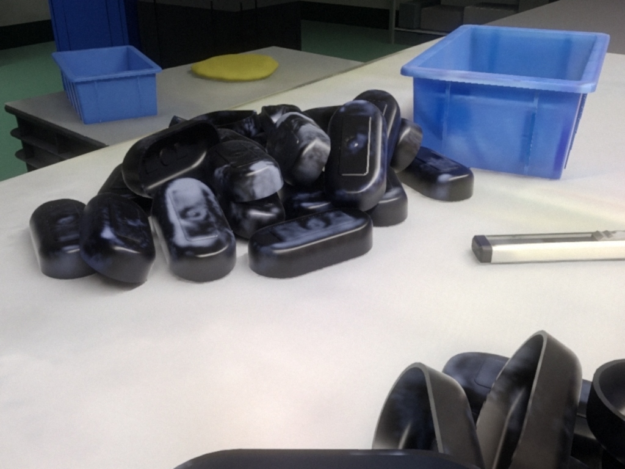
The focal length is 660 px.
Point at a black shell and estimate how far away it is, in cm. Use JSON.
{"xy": [284, 143], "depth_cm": 31.4}
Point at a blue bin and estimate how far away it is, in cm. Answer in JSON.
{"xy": [131, 85], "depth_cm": 72.5}
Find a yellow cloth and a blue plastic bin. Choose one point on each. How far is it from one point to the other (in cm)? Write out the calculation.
Yellow cloth: pixel (257, 67), depth: about 90.1 cm
Blue plastic bin: pixel (497, 90), depth: about 34.3 cm
Gap in the image plane: about 22.9 cm
Depth gap = 90.1 - 34.3 = 55.8 cm
Straight-line distance = sqrt(gap in the image plane^2 + depth gap^2) = sqrt(22.9^2 + 55.8^2) = 60.3 cm
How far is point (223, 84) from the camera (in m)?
0.88
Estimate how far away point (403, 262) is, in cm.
27.4
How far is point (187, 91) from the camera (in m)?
0.85
